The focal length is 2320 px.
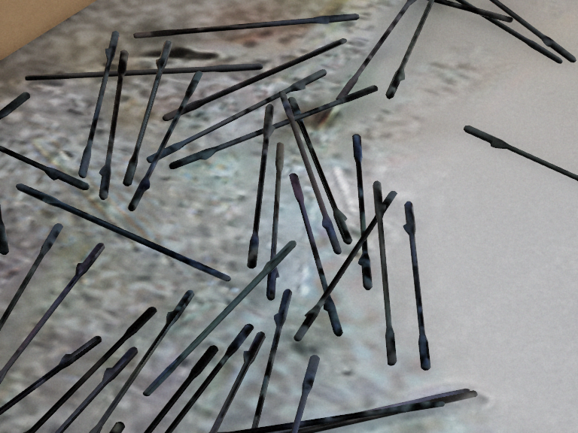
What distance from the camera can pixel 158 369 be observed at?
3.188 ft

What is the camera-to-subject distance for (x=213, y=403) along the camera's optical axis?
0.956 meters

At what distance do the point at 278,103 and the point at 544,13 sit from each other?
0.167m

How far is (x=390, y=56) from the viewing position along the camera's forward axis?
1.174 meters

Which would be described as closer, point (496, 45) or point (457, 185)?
point (457, 185)

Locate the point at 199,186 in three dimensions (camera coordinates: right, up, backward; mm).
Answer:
(-42, 14, -1077)

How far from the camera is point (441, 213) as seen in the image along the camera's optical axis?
1.069 metres

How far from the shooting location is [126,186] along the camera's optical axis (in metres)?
1.073

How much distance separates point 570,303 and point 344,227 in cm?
10.9

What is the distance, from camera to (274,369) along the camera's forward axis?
0.975 meters

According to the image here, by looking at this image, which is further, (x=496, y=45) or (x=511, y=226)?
(x=496, y=45)

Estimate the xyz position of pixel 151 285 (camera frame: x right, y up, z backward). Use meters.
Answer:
(-0.060, -0.030, -1.016)

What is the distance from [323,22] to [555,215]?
18.9cm

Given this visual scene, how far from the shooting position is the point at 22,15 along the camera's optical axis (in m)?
1.153

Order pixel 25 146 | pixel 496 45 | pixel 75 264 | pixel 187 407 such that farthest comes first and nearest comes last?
pixel 496 45 → pixel 25 146 → pixel 75 264 → pixel 187 407

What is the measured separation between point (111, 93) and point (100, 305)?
6.47 inches

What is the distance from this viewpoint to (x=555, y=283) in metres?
1.031

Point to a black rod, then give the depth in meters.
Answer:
(205,152), 1.091 meters
